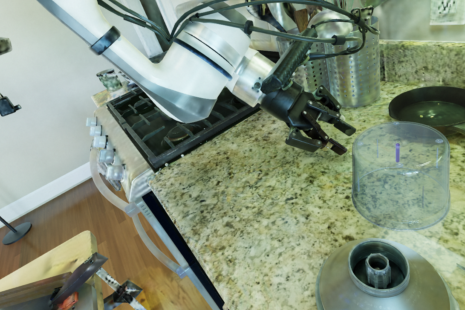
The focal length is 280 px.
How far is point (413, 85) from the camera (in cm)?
69.1
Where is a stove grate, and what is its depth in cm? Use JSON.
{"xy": [195, 140], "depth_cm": 74.2}
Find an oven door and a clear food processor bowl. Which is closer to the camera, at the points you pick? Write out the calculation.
Oven door: at (148, 210), depth ≈ 72.8 cm
Clear food processor bowl: at (393, 194), depth ≈ 36.2 cm
Compare the depths: 36.2 < 72.8
Closer to the camera: clear food processor bowl
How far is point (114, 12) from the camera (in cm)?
35.7
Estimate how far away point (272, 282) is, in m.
0.380
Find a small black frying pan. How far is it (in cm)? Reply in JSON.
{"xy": [437, 111], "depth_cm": 57.4}
